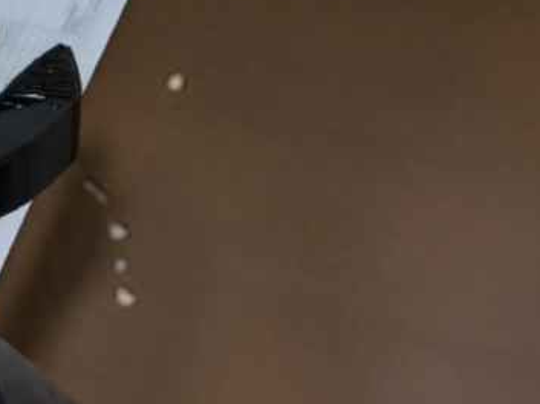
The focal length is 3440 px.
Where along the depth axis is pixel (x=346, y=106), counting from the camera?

Roughly 1.33 metres from the viewpoint.

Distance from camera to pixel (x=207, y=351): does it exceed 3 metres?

No.

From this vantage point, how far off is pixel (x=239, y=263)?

It's about 1.29 metres away.

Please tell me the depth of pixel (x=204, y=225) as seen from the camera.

Around 1.30 metres.

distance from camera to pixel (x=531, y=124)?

1.31 metres from the camera.

